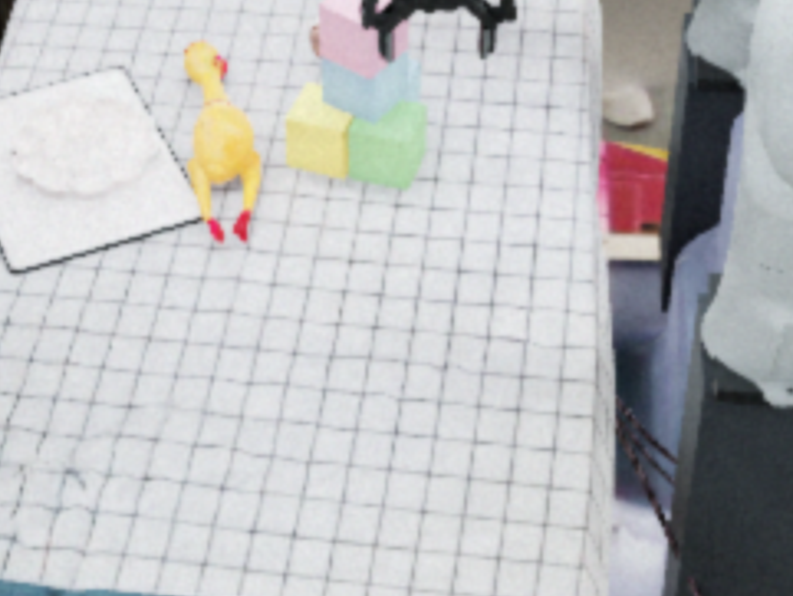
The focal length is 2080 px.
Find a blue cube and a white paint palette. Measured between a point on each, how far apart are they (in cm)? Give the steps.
Blue cube: at (386, 90), depth ≈ 232.5 cm
White paint palette: at (64, 139), depth ≈ 244.5 cm
Offset in the image plane ≈ 36.9 cm
Depth offset = 244.5 - 232.5 = 12.0 cm
Distance = sqrt(offset in the image plane^2 + depth offset^2) = sqrt(36.9^2 + 12.0^2) = 38.8 cm
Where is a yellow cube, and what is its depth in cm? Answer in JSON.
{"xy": [310, 120], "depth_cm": 234.4}
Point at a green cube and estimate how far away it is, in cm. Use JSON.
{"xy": [396, 166], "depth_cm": 233.0}
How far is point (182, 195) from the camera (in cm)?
235.9
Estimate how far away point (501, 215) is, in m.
2.302
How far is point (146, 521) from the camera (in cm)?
199.7
